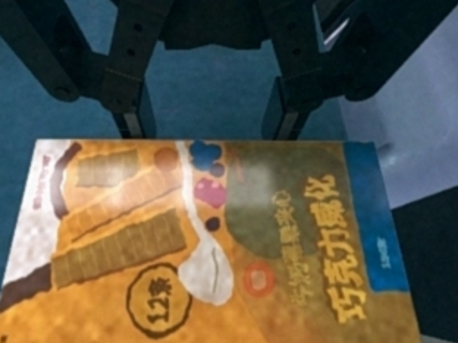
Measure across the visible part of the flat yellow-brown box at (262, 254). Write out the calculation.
Physical size ≈ 15.1 cm
Edge pixels: (10, 253), (401, 255)
Apparent size = sqrt((401 - 10)^2 + (255 - 253)^2) = 391 px
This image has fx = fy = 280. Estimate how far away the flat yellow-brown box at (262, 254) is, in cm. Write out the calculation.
Depth = focal length * physical size / apparent size = 280 * 15.1 / 391 = 10.8 cm
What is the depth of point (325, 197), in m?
0.12
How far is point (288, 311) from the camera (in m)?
0.10
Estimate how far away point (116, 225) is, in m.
0.11
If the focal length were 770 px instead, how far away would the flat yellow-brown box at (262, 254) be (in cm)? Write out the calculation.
Depth = focal length * physical size / apparent size = 770 * 15.1 / 391 = 29.7 cm
